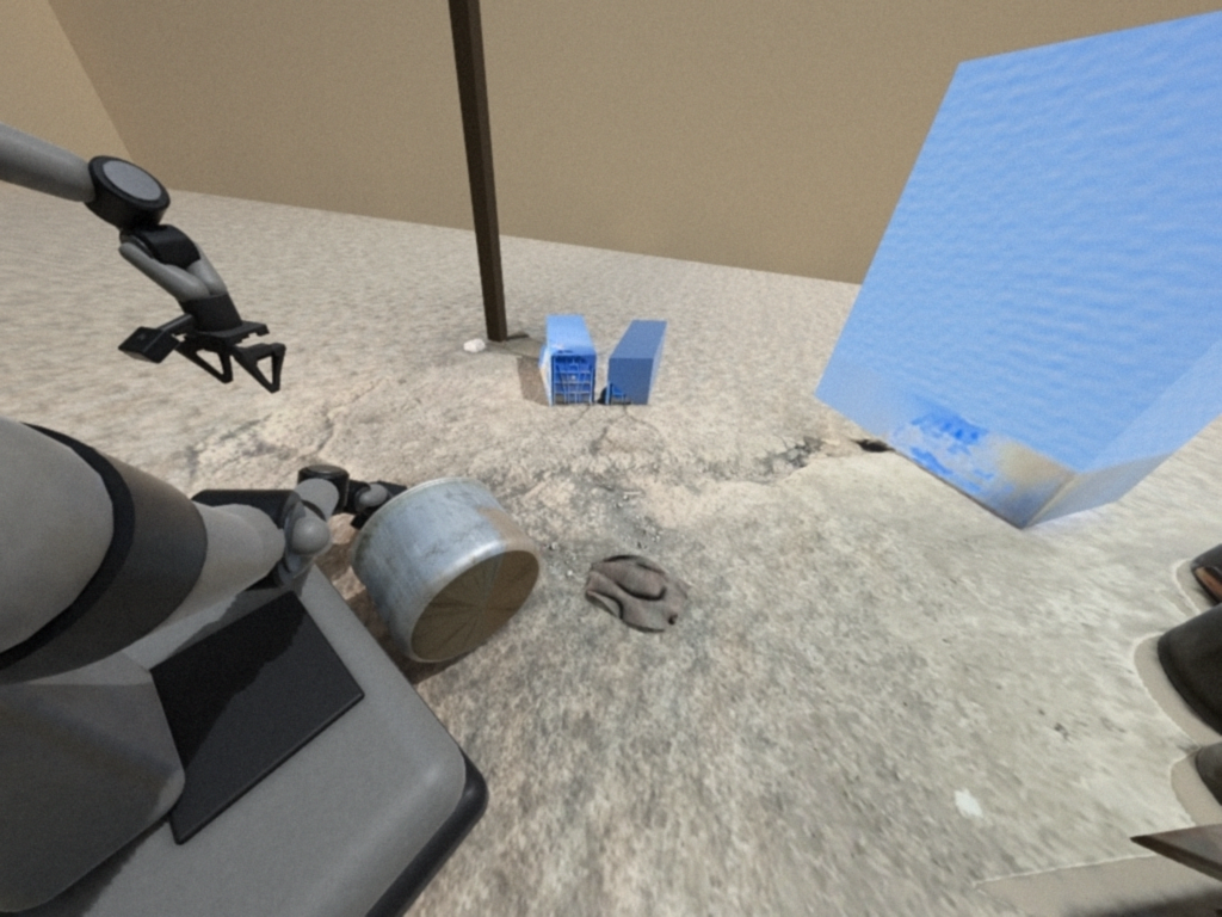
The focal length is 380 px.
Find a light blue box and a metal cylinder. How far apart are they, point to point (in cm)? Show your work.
Light blue box: pixel (567, 385), depth ≈ 131.1 cm
Metal cylinder: pixel (479, 564), depth ≈ 52.8 cm
Offset across the image ≈ 40.2 cm
Depth offset = 131.1 − 52.8 = 78.3 cm
Distance = √(offset across the image² + depth offset²) = √(40.2² + 78.3²) = 88.0 cm
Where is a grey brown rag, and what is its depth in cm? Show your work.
Position in the image: (649, 591)
Edge pixels: (590, 563), (677, 614)
Span in pixels = √((677 − 590)² + (614 − 563)²) = 101 px
True span ≈ 19.8 cm
Distance from the camera = focal length × true span / span in pixels = 380 × 19.8 / 101 = 74.5 cm
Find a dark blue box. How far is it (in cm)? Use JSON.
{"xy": [631, 369], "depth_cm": 131.3}
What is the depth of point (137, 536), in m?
0.137
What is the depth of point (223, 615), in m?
0.472
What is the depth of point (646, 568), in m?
0.790
